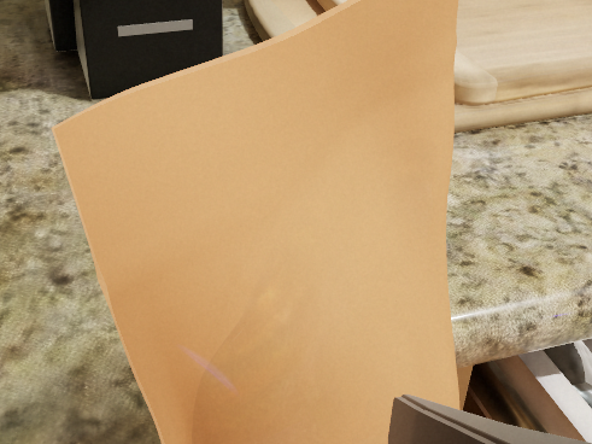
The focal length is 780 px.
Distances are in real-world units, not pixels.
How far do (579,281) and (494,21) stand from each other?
0.267 metres

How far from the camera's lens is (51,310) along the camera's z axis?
35.9cm

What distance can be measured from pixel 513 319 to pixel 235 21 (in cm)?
39.6

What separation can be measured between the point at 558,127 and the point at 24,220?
0.346m

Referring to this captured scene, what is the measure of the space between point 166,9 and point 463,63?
20.0 cm

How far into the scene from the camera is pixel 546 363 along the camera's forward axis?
44.6 centimetres

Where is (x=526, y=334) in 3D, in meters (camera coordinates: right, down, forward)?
(0.112, 0.055, 0.384)

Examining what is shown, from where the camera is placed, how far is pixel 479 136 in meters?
0.513

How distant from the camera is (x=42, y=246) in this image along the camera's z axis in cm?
39.9

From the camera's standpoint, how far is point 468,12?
604 mm

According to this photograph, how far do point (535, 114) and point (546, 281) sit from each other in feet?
0.559

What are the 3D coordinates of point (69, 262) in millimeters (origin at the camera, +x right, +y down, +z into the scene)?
(-115, 20, 389)

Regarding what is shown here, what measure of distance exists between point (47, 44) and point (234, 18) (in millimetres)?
160

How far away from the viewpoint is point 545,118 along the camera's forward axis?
53.0cm

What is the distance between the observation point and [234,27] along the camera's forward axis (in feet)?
2.156

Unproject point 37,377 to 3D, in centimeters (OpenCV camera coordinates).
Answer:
(-10.9, 6.6, 32.5)

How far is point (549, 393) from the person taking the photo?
16.82 inches

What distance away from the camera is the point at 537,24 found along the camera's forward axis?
23.10 inches
